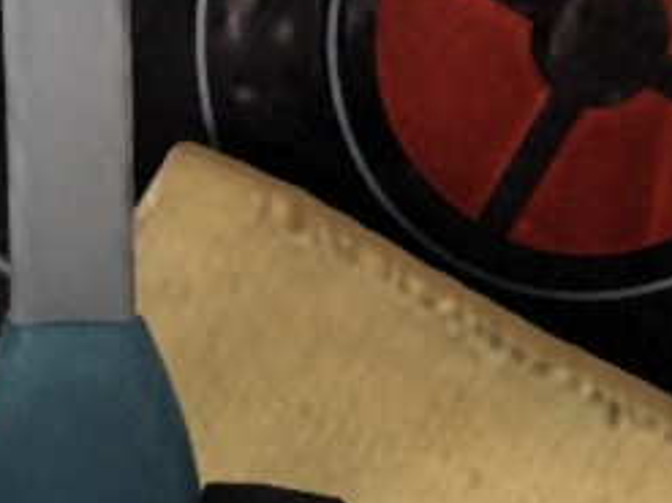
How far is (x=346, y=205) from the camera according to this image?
122mm

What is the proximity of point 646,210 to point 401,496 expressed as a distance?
0.143 ft

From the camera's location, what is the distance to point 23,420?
73 millimetres

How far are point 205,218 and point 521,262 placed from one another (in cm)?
3.9

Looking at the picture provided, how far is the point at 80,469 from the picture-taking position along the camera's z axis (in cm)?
7.4

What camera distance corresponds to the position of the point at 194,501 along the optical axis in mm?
79

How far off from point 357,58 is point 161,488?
59 mm

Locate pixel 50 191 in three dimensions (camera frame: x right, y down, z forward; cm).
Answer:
(-2.0, -0.4, 7.1)

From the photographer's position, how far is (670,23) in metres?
0.120

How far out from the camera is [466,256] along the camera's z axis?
12.5 centimetres

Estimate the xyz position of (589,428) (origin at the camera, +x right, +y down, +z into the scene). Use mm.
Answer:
(26, 19, 115)

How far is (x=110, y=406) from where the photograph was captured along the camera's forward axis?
7.3cm

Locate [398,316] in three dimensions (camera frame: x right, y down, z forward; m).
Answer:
(0.006, 0.007, 0.112)

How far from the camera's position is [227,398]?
0.374 feet

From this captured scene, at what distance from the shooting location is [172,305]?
0.112 meters
